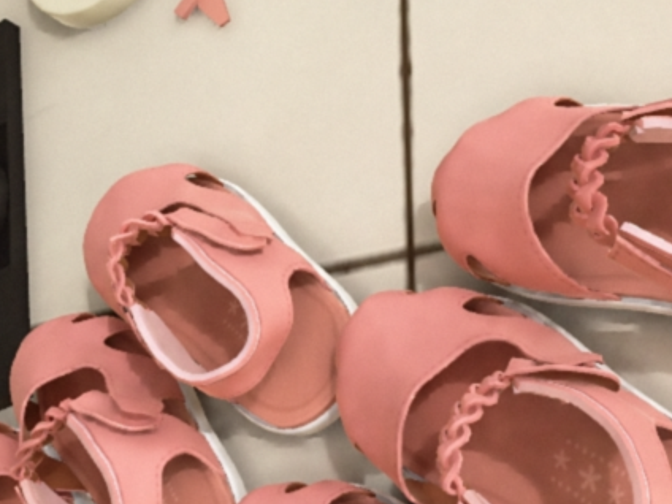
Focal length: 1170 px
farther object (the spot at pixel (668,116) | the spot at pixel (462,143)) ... the spot at pixel (462,143)
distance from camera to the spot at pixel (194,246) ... 407 millimeters
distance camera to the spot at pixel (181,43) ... 537 millimeters
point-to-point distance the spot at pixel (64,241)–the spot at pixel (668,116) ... 312 millimeters
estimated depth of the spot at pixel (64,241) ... 544 millimeters
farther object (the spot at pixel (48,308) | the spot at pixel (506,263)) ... the spot at pixel (48,308)
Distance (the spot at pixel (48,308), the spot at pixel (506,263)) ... 251 millimeters
